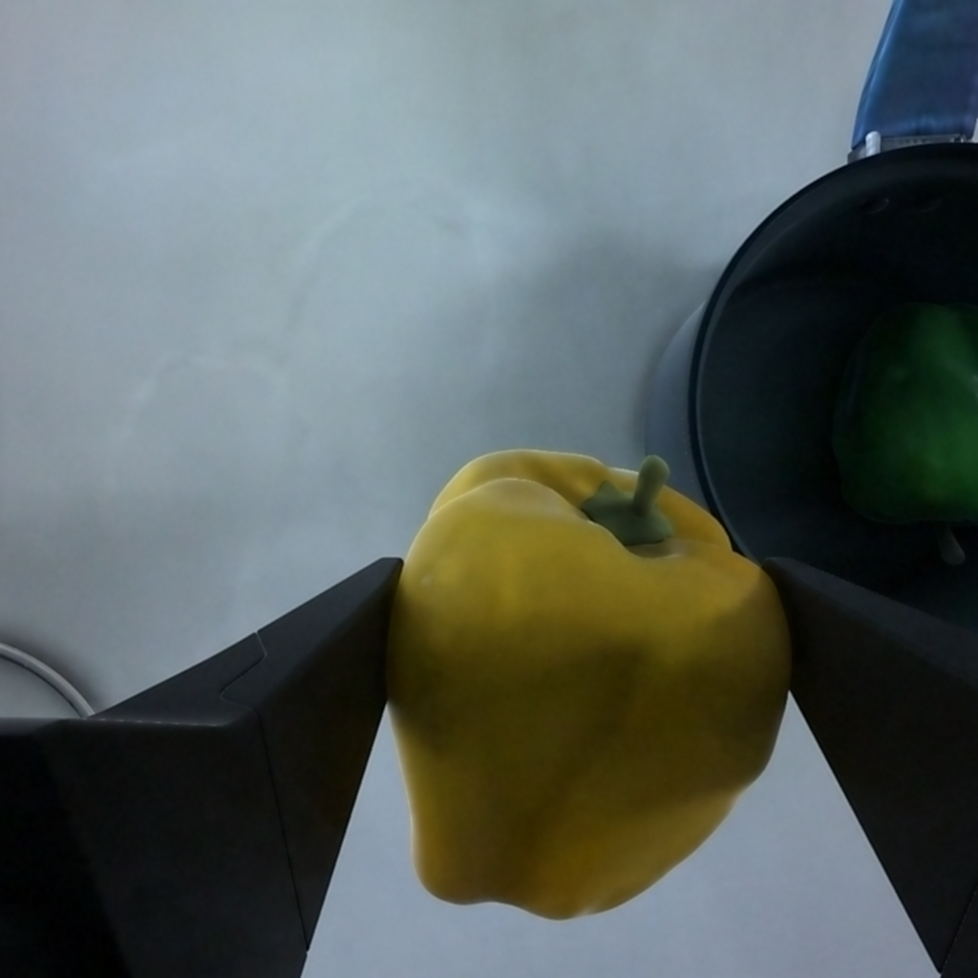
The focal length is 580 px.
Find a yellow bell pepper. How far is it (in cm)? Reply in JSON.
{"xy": [584, 611], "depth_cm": 8.4}
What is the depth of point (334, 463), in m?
0.274
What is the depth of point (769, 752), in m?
0.091
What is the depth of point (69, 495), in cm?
27.6
